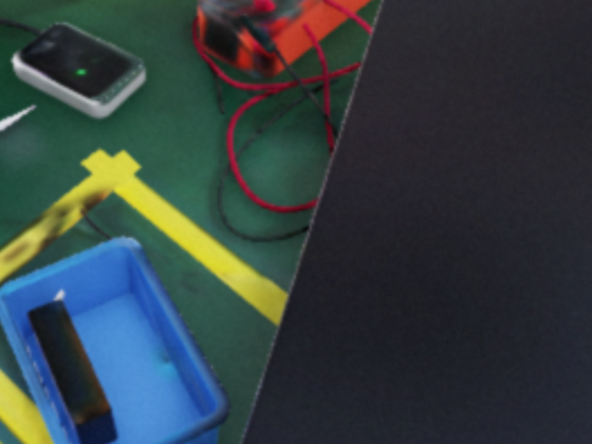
Input: How far do you reckon the spot at [366, 63] is from the small rounded rectangular block at pixel [57, 61]?
Output: 330 mm
Input: Not the pixel distance, the real one: how far is the spot at [236, 153] from the spot at [270, 409]?
Output: 352 mm
Input: Between the spot at [270, 409] and the small rounded rectangular block at pixel [57, 61], which is nearer the lens?
Output: The spot at [270, 409]
Input: I want the one farther from the camera, the spot at [373, 310] or the spot at [88, 84].
Output: The spot at [88, 84]
Input: What's the range from the camera to the spot at [122, 341]?
Output: 606 mm
